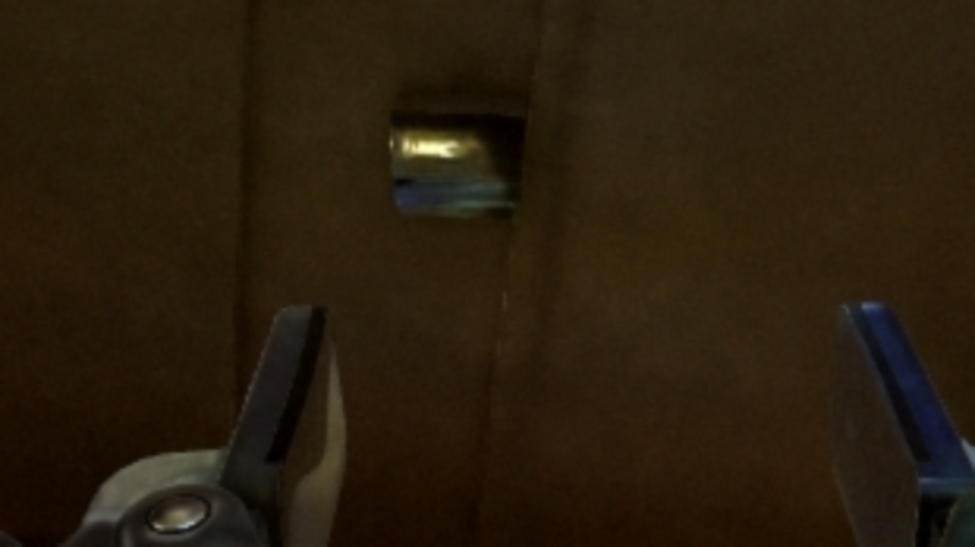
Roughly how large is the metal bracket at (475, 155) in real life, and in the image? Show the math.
Physical size ≈ 4.3 cm
Endpoints: (390, 152), (524, 158)
Size in the image = √((524 − 390)² + (158 − 152)²) = 134 px
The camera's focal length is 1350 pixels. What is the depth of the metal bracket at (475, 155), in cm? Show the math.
Distance = focal length × physical size ÷ size in the image = 1350 × 4.3 ÷ 134 = 43.3 cm
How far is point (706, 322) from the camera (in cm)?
48.0
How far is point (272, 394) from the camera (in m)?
0.14
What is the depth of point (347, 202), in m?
0.46
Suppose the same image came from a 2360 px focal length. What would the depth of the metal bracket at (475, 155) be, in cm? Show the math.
Distance = focal length × physical size ÷ size in the image = 2360 × 4.3 ÷ 134 = 75.7 cm
